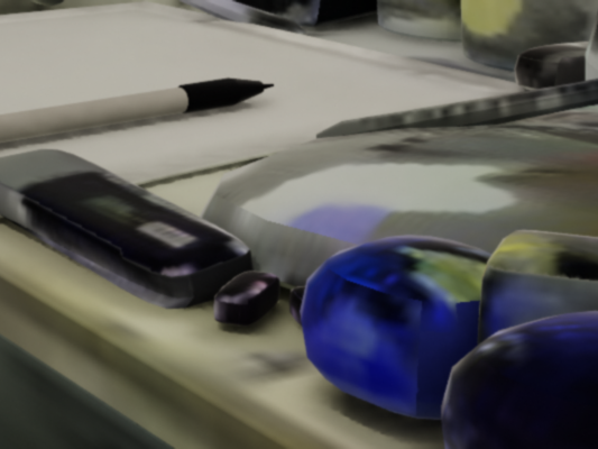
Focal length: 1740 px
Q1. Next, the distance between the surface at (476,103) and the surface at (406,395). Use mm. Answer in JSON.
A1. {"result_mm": 160}

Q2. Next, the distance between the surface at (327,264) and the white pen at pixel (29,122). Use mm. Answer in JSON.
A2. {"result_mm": 220}

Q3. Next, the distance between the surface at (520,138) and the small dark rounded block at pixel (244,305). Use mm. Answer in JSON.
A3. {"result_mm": 103}

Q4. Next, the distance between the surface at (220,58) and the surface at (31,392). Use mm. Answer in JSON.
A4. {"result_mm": 288}

